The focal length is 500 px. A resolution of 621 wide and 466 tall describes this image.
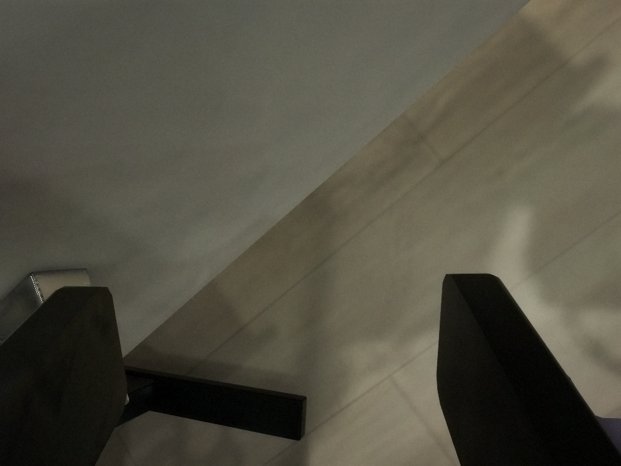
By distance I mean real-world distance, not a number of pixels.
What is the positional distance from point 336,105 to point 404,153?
0.772m

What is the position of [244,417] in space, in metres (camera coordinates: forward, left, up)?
(0.875, 0.115, -0.321)

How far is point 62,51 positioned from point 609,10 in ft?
3.007

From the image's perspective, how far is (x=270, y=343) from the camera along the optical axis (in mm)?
954

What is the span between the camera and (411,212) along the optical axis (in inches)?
34.13

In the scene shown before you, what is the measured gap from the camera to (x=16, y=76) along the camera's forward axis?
0.060m

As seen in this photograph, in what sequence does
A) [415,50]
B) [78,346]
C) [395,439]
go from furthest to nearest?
[395,439]
[415,50]
[78,346]

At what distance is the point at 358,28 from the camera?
99mm

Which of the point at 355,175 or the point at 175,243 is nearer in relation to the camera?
the point at 175,243

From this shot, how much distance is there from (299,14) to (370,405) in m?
0.880

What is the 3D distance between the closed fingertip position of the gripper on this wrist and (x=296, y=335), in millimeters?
874

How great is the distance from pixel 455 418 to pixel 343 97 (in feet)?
0.261

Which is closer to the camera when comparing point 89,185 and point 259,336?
point 89,185

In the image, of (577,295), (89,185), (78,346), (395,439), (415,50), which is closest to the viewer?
(78,346)

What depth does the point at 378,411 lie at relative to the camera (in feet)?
2.895

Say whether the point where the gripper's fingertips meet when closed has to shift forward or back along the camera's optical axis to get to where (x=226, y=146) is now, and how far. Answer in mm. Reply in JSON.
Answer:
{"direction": "forward", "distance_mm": 25}

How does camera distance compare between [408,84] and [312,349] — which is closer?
[408,84]

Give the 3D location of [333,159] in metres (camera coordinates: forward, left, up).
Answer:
(0.156, -0.007, 0.023)

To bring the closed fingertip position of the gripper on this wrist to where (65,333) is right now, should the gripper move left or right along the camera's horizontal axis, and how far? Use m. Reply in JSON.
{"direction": "left", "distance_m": 0.025}

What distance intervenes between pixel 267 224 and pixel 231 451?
92.8 cm

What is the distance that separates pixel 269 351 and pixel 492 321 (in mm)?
925

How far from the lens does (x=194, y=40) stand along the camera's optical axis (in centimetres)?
7.3

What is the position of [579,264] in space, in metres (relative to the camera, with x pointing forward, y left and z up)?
(0.778, -0.417, -0.049)

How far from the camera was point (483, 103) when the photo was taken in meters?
0.829

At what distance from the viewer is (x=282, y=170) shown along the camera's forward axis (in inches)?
5.39

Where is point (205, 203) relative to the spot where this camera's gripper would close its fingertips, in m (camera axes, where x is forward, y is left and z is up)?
(0.043, 0.021, 0.022)

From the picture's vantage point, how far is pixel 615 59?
0.765 meters
